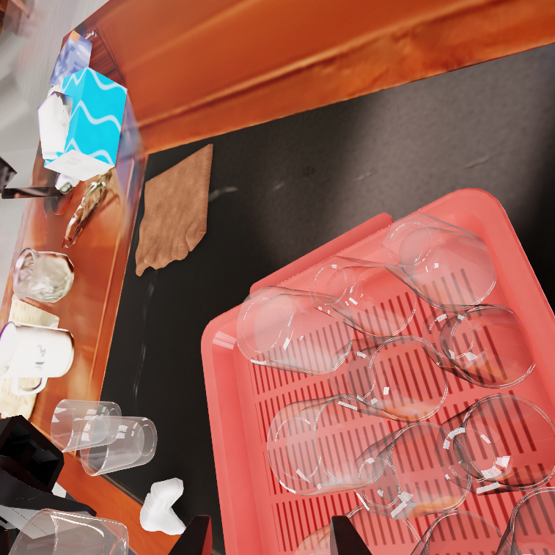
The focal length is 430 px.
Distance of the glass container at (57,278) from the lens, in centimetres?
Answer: Approx. 62.7 cm.
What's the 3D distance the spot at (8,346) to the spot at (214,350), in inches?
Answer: Approx. 16.4 in.
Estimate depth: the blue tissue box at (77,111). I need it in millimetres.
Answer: Approx. 606 mm.
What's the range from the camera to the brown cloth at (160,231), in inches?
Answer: Approx. 20.3 in.
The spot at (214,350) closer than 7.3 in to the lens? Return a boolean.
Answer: False
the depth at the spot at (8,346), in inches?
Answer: Approx. 23.7 in.
